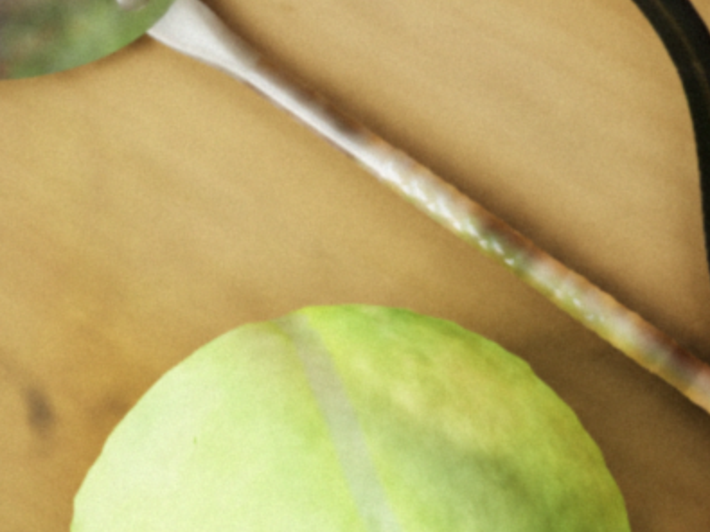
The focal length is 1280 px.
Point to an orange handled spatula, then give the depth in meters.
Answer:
(6, 36), 0.172 meters

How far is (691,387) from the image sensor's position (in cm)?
16.6

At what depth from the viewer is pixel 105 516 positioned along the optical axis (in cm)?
12.6

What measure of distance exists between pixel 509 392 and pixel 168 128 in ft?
0.232

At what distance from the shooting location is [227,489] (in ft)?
0.388

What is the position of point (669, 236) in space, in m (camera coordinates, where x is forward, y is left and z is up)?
(0.177, -0.043, 0.004)

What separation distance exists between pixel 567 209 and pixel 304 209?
36mm

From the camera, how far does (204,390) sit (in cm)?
12.8

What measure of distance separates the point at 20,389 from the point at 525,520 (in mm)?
84

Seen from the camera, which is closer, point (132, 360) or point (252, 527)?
point (252, 527)

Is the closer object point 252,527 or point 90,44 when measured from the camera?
point 252,527

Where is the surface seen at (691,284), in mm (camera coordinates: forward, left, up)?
(177, -46, -3)

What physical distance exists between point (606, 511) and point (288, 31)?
0.270 feet

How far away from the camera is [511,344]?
176 millimetres

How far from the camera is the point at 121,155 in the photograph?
0.581 feet

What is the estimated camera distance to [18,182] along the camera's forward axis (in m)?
0.177

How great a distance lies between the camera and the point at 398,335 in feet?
0.434
